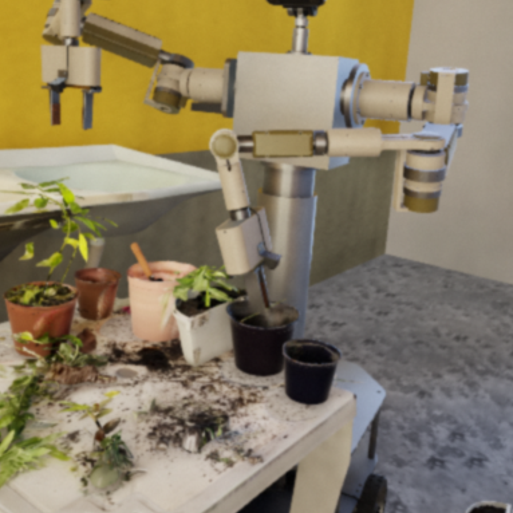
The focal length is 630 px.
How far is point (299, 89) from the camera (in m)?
1.519
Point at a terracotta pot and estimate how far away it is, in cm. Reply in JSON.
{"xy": [50, 319], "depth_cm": 116.1}
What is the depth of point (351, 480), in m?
1.732
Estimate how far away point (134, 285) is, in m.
1.267
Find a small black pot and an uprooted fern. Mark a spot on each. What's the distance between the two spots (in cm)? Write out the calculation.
Small black pot: pixel (308, 367), depth ≈ 105.3 cm
Uprooted fern: pixel (12, 411), depth ≈ 94.7 cm
Difference in the image plane ≈ 46.2 cm
Depth difference = 105.3 - 94.7 = 10.6 cm
Total distance = √(difference in the image plane² + depth difference²) = √(46.2² + 10.6²) = 47.4 cm
